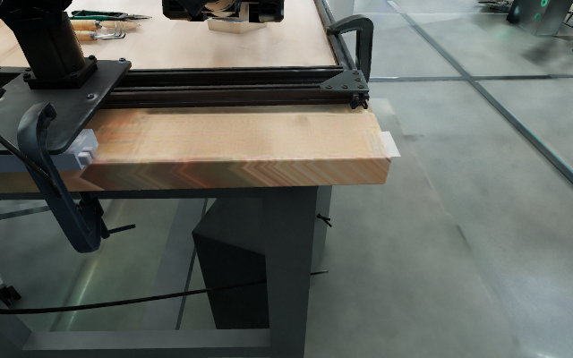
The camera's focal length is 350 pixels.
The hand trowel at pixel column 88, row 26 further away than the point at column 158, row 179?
Yes.

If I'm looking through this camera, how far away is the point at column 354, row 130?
About 15.9 inches.

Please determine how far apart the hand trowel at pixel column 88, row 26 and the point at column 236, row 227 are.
About 19.1 inches.

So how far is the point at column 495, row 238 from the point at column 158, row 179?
About 55.5 inches.

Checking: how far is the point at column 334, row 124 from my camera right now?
About 16.3 inches.

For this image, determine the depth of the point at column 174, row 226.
About 39.9 inches.

